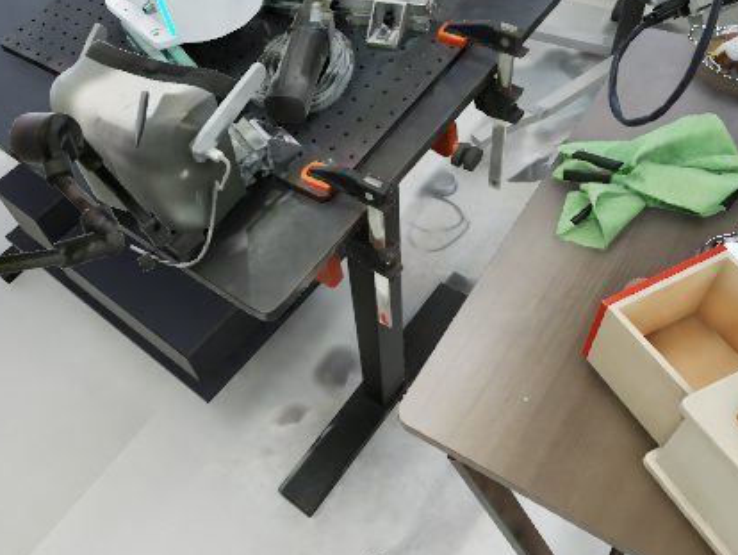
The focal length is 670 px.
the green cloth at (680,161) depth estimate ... 75.2 centimeters
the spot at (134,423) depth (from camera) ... 141.7 centimeters
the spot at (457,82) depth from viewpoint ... 80.1 centimeters
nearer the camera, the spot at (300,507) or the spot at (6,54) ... the spot at (6,54)
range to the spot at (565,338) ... 67.6 centimeters
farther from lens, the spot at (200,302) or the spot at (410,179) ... the spot at (410,179)
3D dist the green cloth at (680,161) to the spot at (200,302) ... 83.5 centimeters
